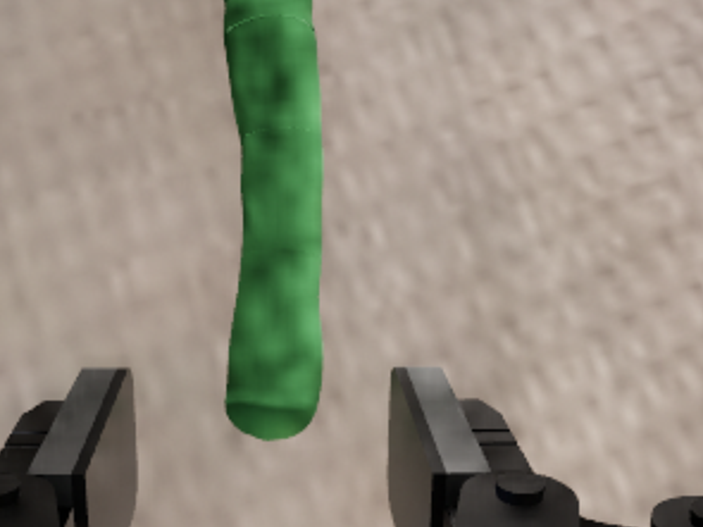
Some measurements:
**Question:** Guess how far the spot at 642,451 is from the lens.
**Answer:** about 220mm

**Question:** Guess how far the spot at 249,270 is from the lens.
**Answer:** about 157mm

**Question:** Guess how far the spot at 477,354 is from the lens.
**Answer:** about 225mm

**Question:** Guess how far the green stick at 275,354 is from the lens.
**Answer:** about 152mm

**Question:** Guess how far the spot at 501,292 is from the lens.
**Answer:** about 229mm

